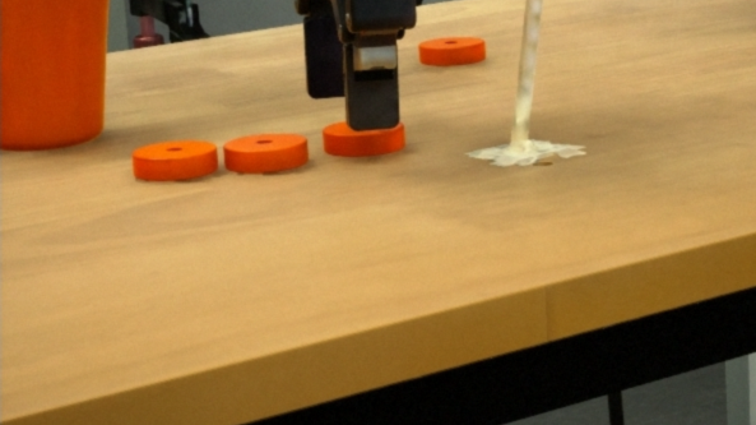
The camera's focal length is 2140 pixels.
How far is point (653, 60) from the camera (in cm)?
115.1
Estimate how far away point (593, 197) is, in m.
0.848
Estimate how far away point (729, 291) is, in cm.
77.7
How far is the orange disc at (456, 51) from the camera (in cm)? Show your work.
Real span ~ 3.6 cm
Endpoints: (419, 51), (485, 51)
Span in the image = 485 - 419 = 66 px
Depth = focal length * real span / span in the image = 2140 * 3.6 / 66 = 116.7 cm
